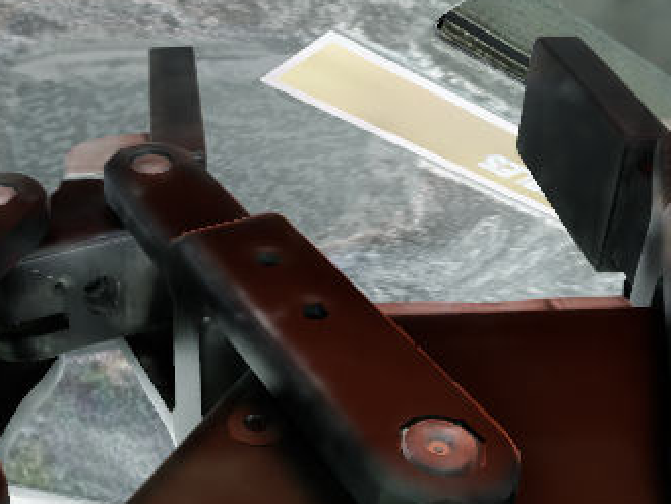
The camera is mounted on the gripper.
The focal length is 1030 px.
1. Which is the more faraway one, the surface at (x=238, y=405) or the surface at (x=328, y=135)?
surface at (x=328, y=135)
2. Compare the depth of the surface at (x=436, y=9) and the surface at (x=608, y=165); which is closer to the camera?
surface at (x=608, y=165)
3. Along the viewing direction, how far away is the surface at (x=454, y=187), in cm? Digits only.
35.7
